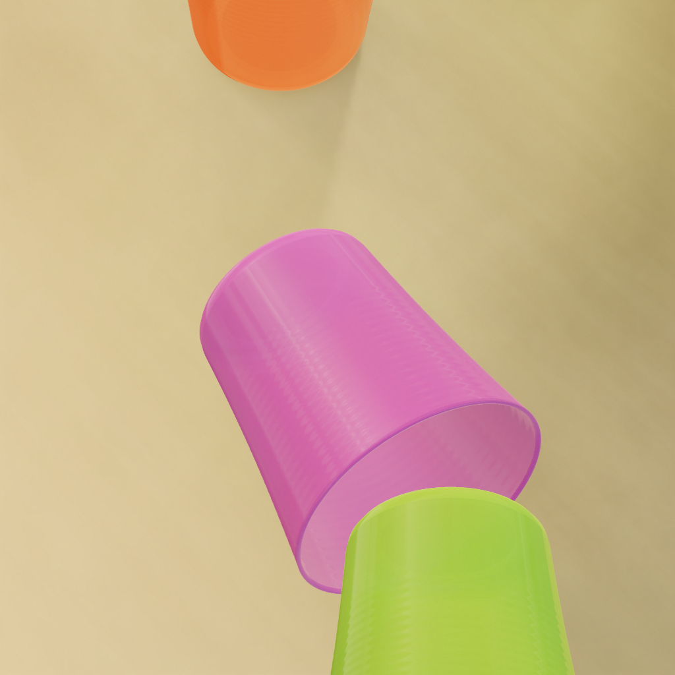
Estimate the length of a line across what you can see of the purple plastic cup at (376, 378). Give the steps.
True size ≈ 6.1 cm
Edge pixels: (249, 447), (452, 338)
Apparent size = √((452 − 249)² + (447 − 338)²) = 230 px
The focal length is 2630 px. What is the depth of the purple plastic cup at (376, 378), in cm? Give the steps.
Depth = focal length × true size ÷ apparent size = 2630 × 6.1 ÷ 230 = 69.8 cm
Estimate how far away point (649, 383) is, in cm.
75.7
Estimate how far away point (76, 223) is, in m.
0.778
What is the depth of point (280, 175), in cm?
78.9
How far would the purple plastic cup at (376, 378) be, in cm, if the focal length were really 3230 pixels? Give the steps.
Depth = focal length × true size ÷ apparent size = 3230 × 6.1 ÷ 230 = 85.7 cm
